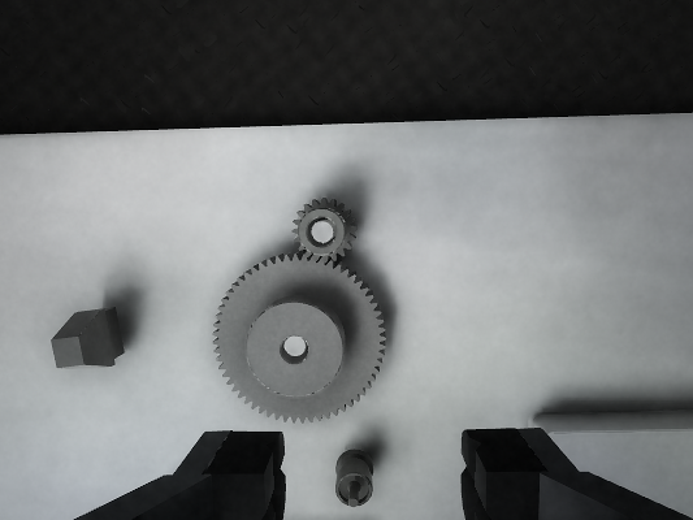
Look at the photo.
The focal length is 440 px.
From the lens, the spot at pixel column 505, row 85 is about 16.5 centimeters away.
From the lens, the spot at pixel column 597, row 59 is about 16.2 centimeters away.
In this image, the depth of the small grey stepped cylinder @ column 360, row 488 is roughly 16.3 centimeters.
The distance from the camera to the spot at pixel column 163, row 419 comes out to 17.7 centimeters.
